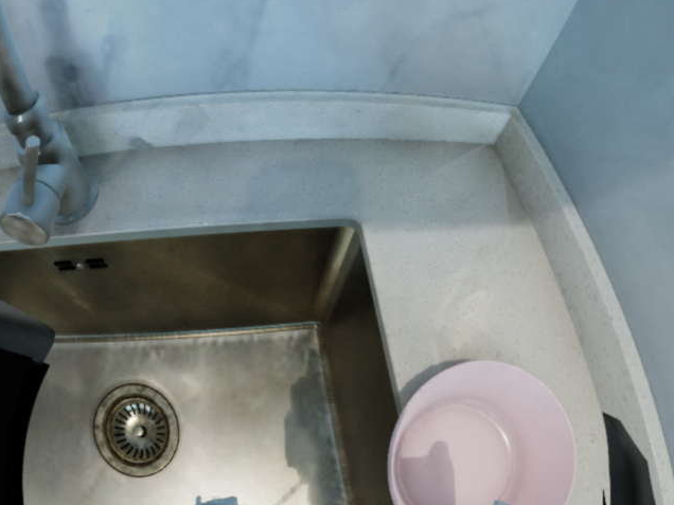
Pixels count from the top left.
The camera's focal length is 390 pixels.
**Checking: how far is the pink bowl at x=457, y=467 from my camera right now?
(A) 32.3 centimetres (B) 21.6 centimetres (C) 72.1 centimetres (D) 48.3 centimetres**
B

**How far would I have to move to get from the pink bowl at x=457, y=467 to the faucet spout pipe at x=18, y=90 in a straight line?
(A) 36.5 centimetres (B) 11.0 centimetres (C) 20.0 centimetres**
A

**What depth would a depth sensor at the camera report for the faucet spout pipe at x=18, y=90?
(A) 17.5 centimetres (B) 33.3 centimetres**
A

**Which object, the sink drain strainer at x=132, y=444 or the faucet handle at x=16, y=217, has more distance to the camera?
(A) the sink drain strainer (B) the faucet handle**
A

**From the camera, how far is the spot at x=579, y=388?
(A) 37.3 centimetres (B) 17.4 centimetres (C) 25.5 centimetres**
C

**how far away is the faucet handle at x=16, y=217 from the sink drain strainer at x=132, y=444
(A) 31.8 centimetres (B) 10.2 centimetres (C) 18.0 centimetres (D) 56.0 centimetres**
A

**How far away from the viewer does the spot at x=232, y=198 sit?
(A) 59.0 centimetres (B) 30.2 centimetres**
B

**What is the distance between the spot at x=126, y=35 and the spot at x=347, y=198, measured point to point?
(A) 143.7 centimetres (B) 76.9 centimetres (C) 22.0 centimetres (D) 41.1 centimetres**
C

